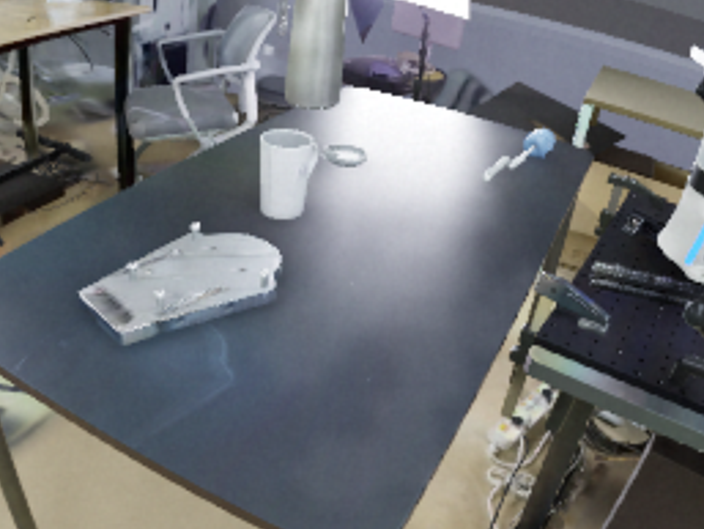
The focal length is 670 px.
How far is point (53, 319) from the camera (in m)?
0.757
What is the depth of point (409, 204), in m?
1.167
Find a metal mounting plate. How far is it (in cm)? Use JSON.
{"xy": [179, 294], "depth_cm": 80.7}
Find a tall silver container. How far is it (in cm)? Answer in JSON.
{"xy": [313, 4], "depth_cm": 95.5}
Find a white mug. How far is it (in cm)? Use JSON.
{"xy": [278, 187], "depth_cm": 102.3}
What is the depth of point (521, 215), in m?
1.196
